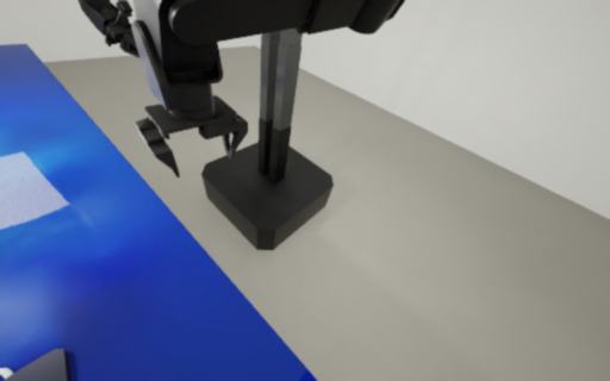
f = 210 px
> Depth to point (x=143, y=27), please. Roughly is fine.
8 in.
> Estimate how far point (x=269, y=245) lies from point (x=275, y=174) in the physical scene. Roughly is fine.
15 in.
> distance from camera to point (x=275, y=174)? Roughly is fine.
46 in.
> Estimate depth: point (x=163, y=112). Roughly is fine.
11 in.
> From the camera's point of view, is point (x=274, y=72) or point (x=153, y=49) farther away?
Point (x=274, y=72).
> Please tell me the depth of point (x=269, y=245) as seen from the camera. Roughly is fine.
45 in.
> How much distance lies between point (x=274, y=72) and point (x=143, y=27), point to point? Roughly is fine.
30 in.
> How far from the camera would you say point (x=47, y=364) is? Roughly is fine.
10 in.
